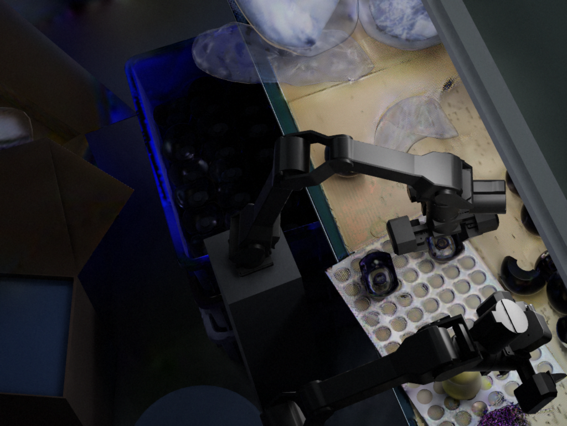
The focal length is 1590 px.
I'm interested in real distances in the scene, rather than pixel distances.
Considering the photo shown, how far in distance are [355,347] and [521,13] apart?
1.223m

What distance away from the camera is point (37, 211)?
10.636ft

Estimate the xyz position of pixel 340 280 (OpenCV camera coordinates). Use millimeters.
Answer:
(101, 120, 2829)

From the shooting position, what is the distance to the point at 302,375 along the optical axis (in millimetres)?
3242

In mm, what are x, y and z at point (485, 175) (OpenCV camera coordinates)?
(369, -69, 2901)

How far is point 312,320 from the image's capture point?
3486mm

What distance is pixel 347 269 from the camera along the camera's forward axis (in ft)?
9.300

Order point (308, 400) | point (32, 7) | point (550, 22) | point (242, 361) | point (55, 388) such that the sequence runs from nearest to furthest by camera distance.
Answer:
point (308, 400)
point (550, 22)
point (55, 388)
point (242, 361)
point (32, 7)

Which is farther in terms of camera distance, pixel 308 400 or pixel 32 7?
pixel 32 7

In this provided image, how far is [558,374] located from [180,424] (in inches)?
35.92

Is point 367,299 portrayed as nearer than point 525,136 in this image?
No

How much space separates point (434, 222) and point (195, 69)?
36.34 inches

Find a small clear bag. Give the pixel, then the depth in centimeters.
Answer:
(409, 113), 292.0 centimeters

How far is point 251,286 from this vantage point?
2849mm

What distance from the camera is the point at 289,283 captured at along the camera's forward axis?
9.360ft

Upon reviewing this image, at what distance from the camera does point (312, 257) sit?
3.237 m

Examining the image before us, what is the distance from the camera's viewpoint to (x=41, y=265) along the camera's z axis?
323.7cm

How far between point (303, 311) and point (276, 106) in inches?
15.44

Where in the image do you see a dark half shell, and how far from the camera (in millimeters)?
[385,278], 2796 millimeters
